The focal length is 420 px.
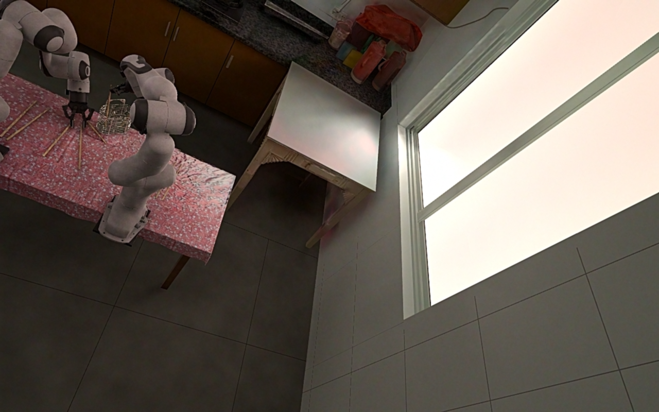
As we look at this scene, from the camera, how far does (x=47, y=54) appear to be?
171.5 cm

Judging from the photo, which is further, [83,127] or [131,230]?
[83,127]

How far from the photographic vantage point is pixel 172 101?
1496 millimetres

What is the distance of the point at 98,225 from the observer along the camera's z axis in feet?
5.989

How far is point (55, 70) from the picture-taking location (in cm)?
181.5

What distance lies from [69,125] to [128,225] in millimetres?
623

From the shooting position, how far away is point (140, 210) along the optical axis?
1.843m

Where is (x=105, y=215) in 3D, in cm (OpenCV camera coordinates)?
(-100.0, 4.0, 186.2)

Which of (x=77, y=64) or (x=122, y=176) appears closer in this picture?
(x=122, y=176)

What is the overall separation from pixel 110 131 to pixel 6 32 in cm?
74.0

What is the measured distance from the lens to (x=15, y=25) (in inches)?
56.13

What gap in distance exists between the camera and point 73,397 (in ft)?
6.658

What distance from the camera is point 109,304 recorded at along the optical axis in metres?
2.324

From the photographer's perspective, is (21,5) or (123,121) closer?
(21,5)

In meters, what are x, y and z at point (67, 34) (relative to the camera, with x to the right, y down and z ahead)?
(-1.001, -0.655, 1.593)

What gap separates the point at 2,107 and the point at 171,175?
0.611 meters

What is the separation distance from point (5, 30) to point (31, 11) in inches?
4.70

